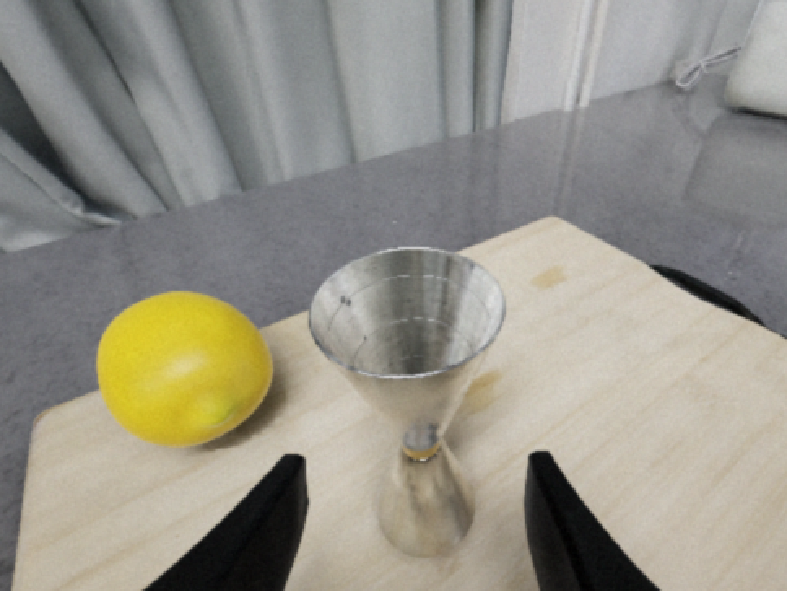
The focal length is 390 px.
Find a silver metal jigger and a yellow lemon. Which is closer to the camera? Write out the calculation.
Silver metal jigger: pixel (447, 308), depth ≈ 11.8 cm
Yellow lemon: pixel (147, 378), depth ≈ 15.1 cm
Depths: 11.8 < 15.1
Closer: silver metal jigger
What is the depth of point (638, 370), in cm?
22.3
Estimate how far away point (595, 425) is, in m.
0.196
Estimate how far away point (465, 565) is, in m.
0.150
